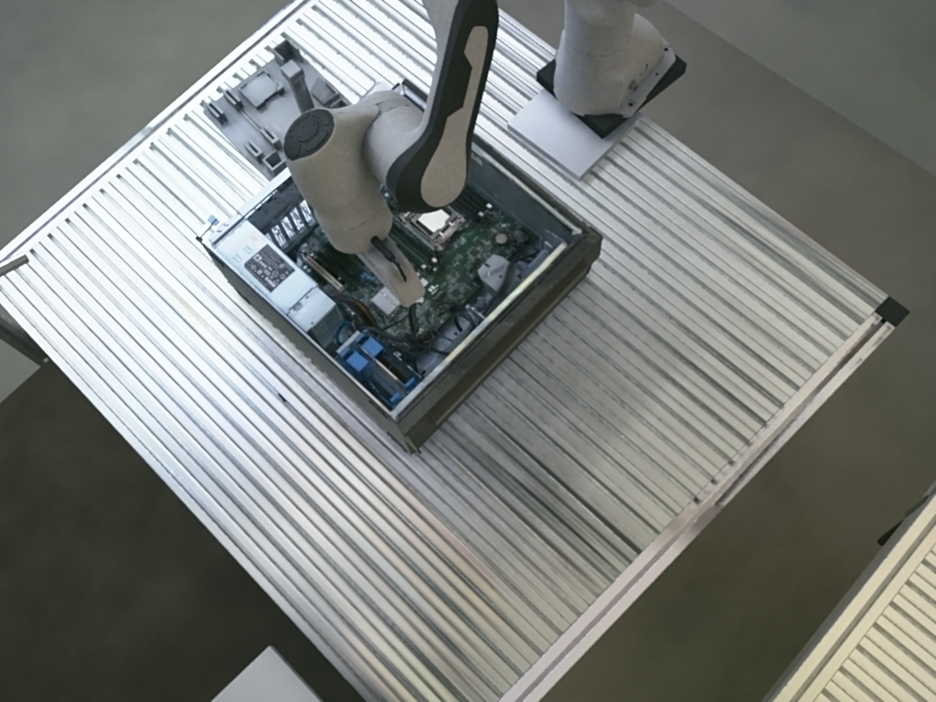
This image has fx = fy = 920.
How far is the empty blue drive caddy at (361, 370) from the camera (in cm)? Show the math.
True span: about 11.1 cm
Edges: (341, 352), (397, 403)
Span in pixels = sqrt((397 - 341)^2 + (403 - 352)^2) = 76 px
Depth = focal length * true span / span in pixels = 920 * 11.1 / 76 = 134.4 cm
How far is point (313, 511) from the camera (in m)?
1.423
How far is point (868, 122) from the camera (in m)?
2.506
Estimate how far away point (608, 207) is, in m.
1.580
